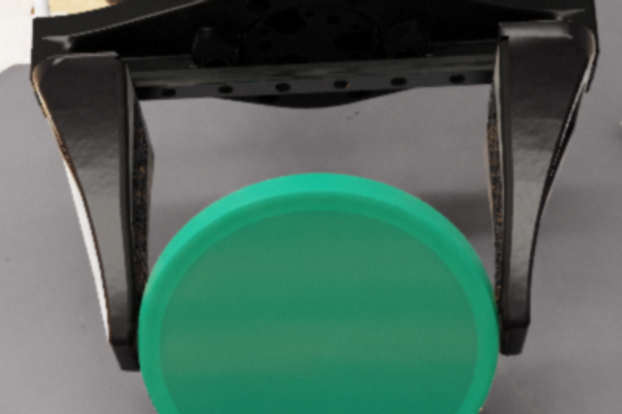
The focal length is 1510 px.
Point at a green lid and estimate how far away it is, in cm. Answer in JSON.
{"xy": [282, 394], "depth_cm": 36.8}
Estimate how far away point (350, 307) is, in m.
0.35
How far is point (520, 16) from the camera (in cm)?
38.1
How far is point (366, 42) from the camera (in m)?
0.40
